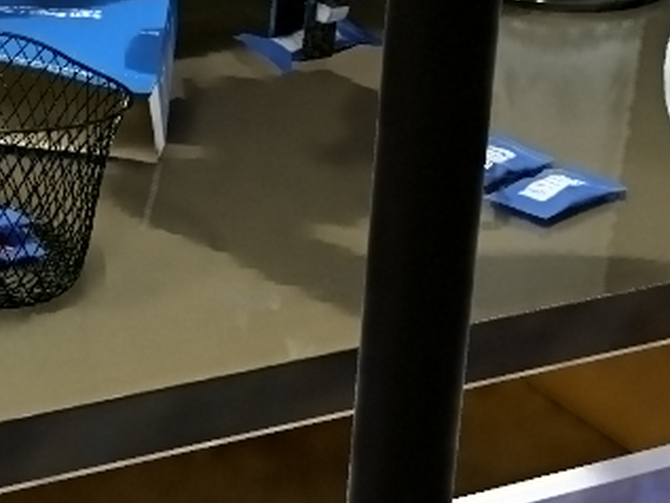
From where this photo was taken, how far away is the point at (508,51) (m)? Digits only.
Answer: 1.82
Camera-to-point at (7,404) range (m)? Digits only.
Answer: 1.21
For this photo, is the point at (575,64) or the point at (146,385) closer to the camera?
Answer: point at (146,385)
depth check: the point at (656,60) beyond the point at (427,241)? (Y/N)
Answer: Y
